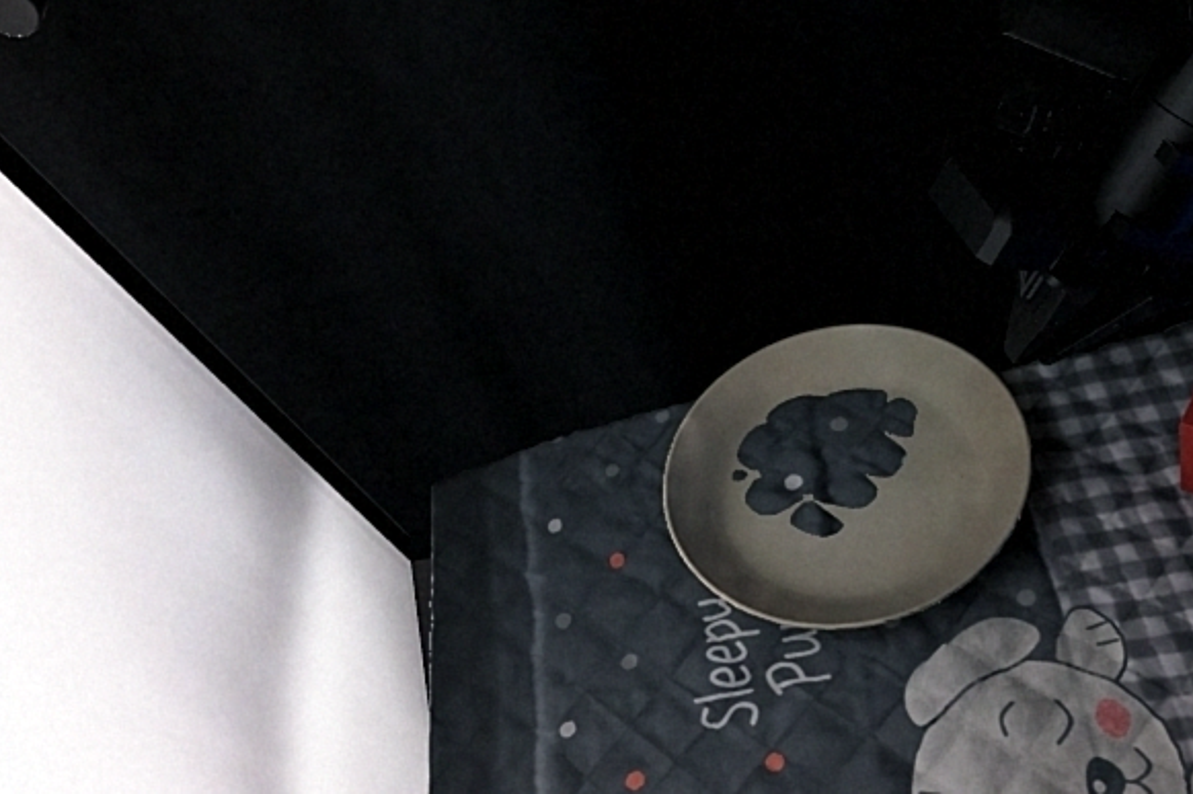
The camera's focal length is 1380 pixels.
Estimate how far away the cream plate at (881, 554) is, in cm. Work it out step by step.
Actual span ≈ 19.7 cm
Opposite edges: (663, 477), (1030, 477)
Apparent span = 1030 − 663 = 367 px
Depth = focal length × actual span / apparent span = 1380 × 19.7 / 367 = 74.1 cm
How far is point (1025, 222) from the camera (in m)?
0.625
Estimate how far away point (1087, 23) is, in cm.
60.0
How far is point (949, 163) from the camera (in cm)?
65.9
